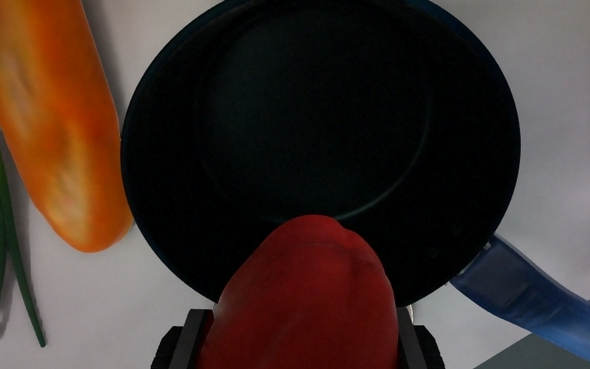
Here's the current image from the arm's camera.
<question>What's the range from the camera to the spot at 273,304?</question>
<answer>9.7 centimeters</answer>
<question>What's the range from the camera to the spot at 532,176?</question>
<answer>26.0 centimeters</answer>
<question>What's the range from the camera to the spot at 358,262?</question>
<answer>10.5 centimeters</answer>
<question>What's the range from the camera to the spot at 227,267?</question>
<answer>22.1 centimeters</answer>
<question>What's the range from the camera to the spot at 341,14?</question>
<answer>20.5 centimeters</answer>
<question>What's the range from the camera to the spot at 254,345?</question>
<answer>9.8 centimeters</answer>
